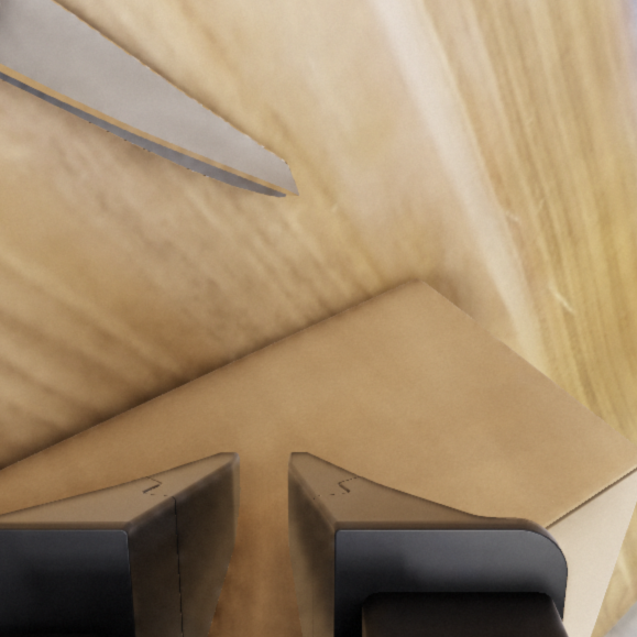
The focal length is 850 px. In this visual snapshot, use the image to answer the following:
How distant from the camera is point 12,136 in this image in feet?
0.524

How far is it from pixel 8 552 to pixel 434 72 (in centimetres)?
16.2

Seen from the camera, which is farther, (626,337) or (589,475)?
(626,337)

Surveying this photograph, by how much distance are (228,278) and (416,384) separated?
56 mm

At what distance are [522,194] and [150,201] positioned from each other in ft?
0.440

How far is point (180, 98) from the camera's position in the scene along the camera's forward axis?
0.553 ft

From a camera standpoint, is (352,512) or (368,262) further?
(368,262)

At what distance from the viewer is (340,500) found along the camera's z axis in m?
0.120

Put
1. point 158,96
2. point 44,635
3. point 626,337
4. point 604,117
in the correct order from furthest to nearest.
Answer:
point 626,337, point 604,117, point 158,96, point 44,635

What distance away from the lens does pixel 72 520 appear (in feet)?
0.347

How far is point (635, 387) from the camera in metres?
0.419

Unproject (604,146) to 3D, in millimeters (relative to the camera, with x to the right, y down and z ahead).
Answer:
(96, -58, 287)

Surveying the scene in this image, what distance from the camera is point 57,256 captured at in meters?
0.180

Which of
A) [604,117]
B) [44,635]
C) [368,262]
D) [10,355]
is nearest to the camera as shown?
[44,635]

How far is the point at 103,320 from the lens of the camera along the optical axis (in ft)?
0.643

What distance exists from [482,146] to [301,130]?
69 millimetres

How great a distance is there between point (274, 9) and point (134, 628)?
5.05 inches

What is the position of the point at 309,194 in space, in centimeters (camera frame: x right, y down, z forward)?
(-0.2, -3.1, 21.5)

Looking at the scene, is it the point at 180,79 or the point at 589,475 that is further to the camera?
the point at 589,475

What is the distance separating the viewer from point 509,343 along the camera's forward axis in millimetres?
319

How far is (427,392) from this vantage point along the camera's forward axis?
0.220 meters

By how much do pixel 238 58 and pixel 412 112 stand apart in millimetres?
58

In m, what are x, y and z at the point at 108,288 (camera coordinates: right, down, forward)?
(-0.048, -0.007, 0.192)
